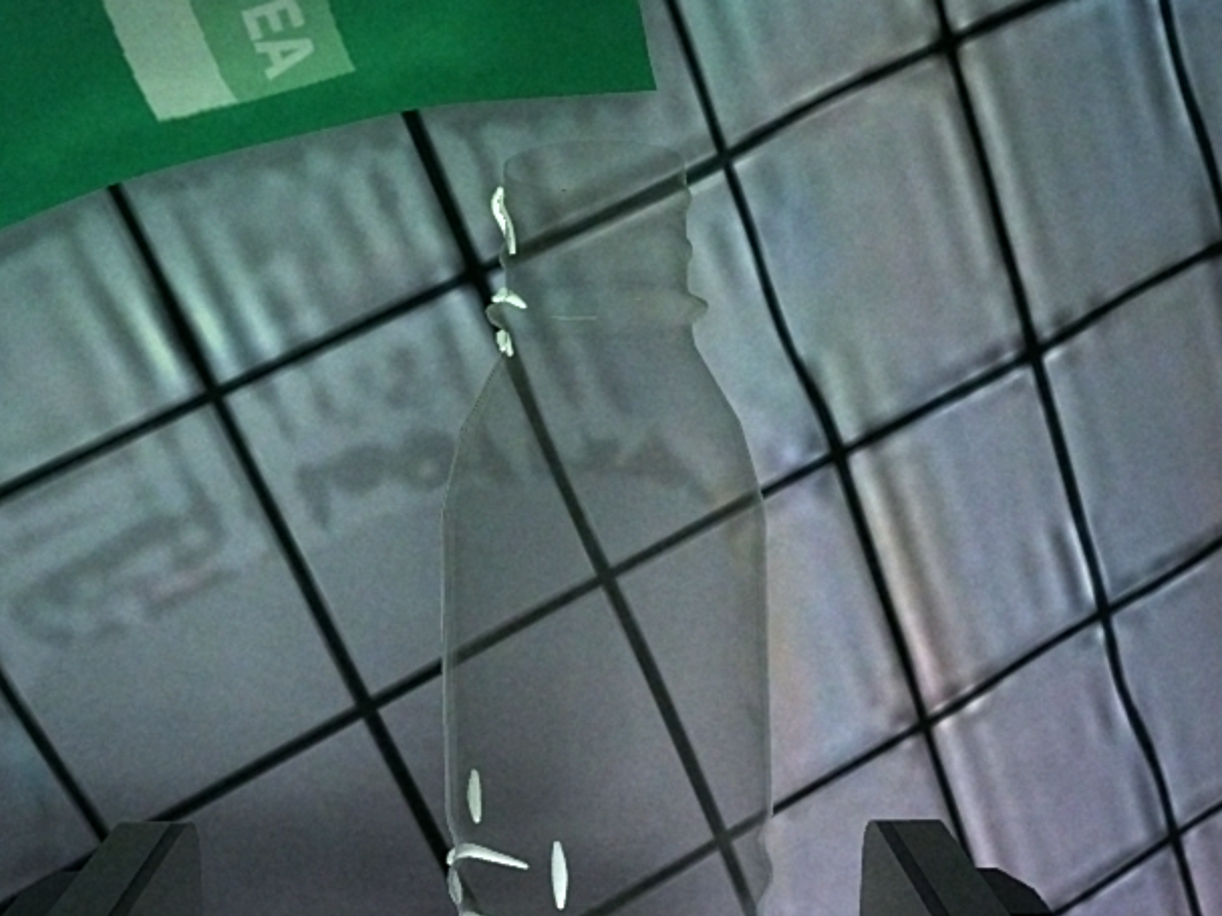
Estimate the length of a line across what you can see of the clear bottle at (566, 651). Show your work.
Real size ≈ 3.9 cm
Opposite edges: (443, 655), (768, 647)
Apparent size = √((768 − 443)² + (655 − 647)²) = 325 px
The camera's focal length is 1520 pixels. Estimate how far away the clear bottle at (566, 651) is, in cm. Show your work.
Distance = focal length × real size ÷ apparent size = 1520 × 3.9 ÷ 325 = 18.2 cm
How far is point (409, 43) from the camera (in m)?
0.186
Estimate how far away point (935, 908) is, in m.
0.128
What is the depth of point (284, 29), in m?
0.180
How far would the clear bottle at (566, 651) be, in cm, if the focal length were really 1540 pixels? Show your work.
Distance = focal length × real size ÷ apparent size = 1540 × 3.9 ÷ 325 = 18.5 cm
